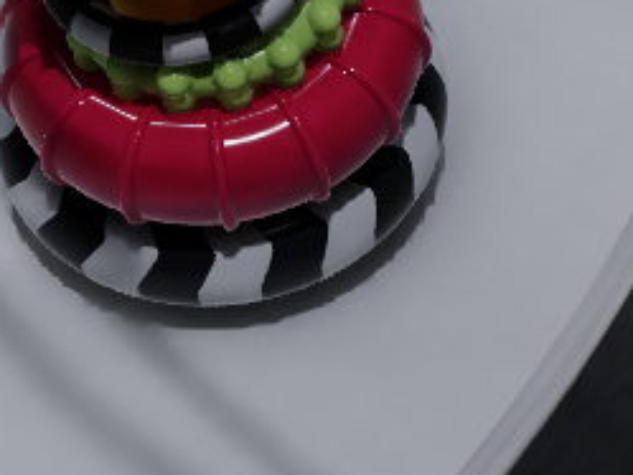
Operator: Estimate, in the real 3D scene, the distance from pixel x=471, y=120 to the small striped ring near x=74, y=13. I need it in centimeters. Use a full sentence.
Robot: The distance of pixel x=471, y=120 from the small striped ring near x=74, y=13 is about 11.3 centimetres.
Operator: Tell me if pixel x=471, y=120 is nearer to the camera than 20 centimetres. Return a boolean.
Robot: False
Operator: I want to know how far the small striped ring near x=74, y=13 is from the camera. I need it in centimeters. Use a full sentence.
Robot: Seen from the camera, the small striped ring near x=74, y=13 lies at a depth of 38.8 centimetres.
Operator: Report the depth value at pixel x=62, y=306. I need it in centimeters. Use a full sentence.
Robot: Pixel x=62, y=306 has a depth from the camera of 43.6 centimetres.
Operator: If I'm looking through this camera, how far away is pixel x=334, y=240 in centimeters? Use a full sentence.
Robot: Along the camera's viewing axis, pixel x=334, y=240 is 41.6 centimetres out.
Operator: Could you estimate how far pixel x=64, y=250 is from the camera in centimeters? Use a full sentence.
Robot: From the viewpoint of this photo, pixel x=64, y=250 is 42.4 centimetres away.
